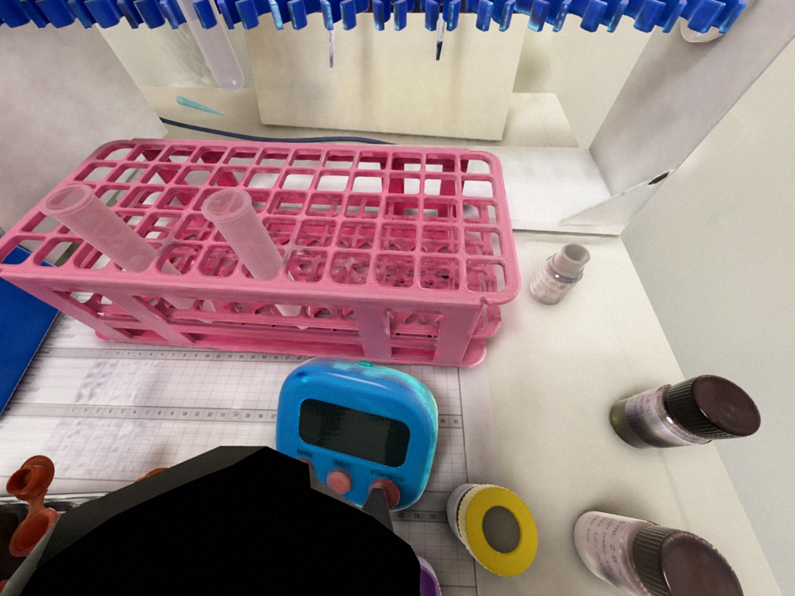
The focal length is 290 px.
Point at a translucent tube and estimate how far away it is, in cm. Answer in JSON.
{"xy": [87, 207], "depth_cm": 10.5}
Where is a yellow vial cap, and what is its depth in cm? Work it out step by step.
Pixel: (504, 538)
Endpoints: (472, 555), (524, 503)
Size in pixels = √((524 - 472)² + (555 - 503)²) = 74 px
Physical size ≈ 2.3 cm
Distance = focal length · physical size / size in pixels = 290 · 2.3 / 74 = 9.0 cm
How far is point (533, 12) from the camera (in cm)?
12.6
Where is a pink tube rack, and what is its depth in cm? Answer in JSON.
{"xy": [461, 344], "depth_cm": 14.6}
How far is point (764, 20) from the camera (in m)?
0.130
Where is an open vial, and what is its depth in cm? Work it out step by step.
Pixel: (563, 263)
Endpoints: (535, 300), (584, 247)
Size in pixels = √((584 - 535)² + (300 - 247)²) = 72 px
Physical size ≈ 4.3 cm
Distance = focal length · physical size / size in pixels = 290 · 4.3 / 72 = 17.3 cm
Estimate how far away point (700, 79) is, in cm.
15.9
